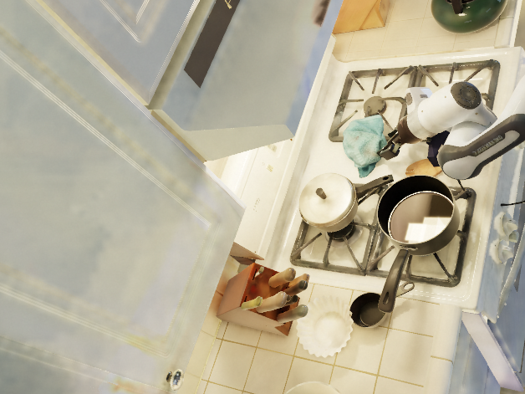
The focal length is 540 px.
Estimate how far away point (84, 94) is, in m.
0.706
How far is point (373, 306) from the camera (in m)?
1.321
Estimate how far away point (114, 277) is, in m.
0.772
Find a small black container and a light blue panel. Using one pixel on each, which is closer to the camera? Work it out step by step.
Small black container: pixel (364, 309), depth ≈ 132.7 cm
Light blue panel: pixel (524, 371), depth ≈ 184.4 cm
Compare the depths: 132.7 < 184.4
Closer: small black container
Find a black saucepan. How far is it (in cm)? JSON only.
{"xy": [409, 202], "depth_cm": 137.9}
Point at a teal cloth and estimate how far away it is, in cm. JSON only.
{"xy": [364, 145], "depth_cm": 151.7}
